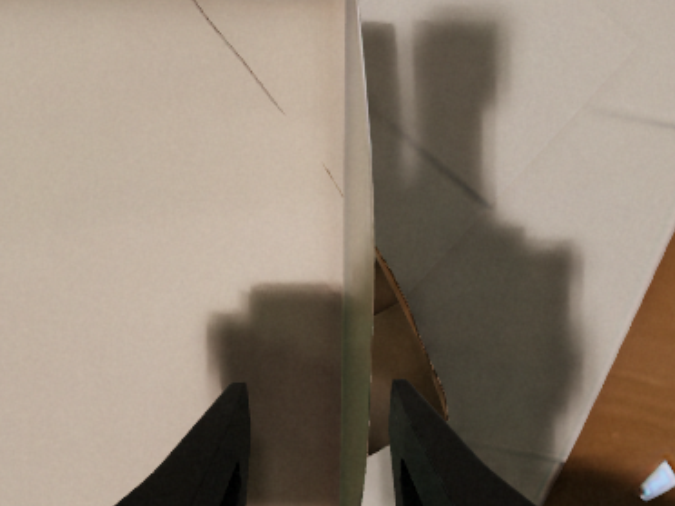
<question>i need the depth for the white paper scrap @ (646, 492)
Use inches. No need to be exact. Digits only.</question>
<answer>10</answer>
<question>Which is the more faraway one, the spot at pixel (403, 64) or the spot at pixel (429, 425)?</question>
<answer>spot at pixel (403, 64)</answer>
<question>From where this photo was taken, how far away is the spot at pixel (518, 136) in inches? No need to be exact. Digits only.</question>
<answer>7</answer>
